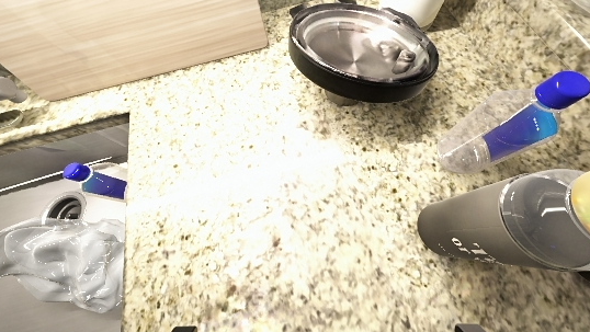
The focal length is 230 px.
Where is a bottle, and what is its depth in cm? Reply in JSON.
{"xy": [541, 203], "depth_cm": 14.9}
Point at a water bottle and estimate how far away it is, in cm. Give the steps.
Pixel: (101, 185)
Edges: (100, 198), (107, 163)
Apparent size = √((107 - 100)² + (198 - 163)²) = 36 px
True size ≈ 6.5 cm
Distance from the camera = focal length × true size / apparent size = 230 × 6.5 / 36 = 41.5 cm
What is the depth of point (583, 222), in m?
0.13
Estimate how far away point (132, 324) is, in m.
0.30
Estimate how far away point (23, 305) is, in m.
0.48
